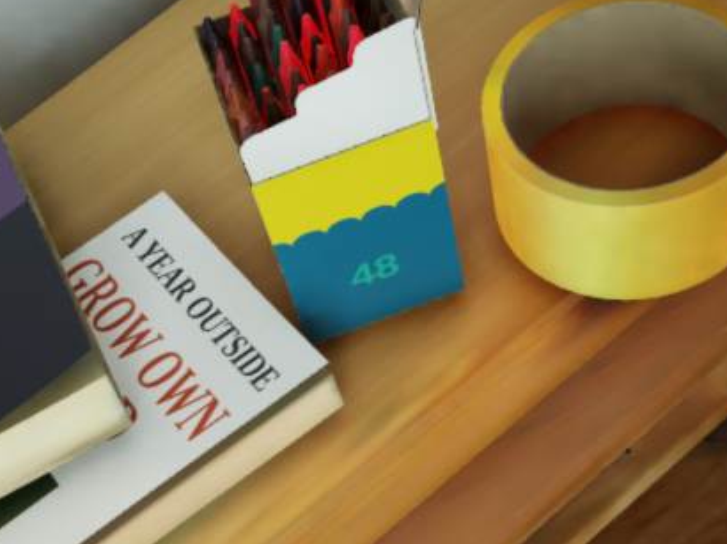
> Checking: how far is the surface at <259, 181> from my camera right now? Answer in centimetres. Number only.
41.6
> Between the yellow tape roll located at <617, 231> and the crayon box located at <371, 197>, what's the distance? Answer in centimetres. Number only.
7.6
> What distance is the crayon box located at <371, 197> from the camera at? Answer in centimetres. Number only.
43.5
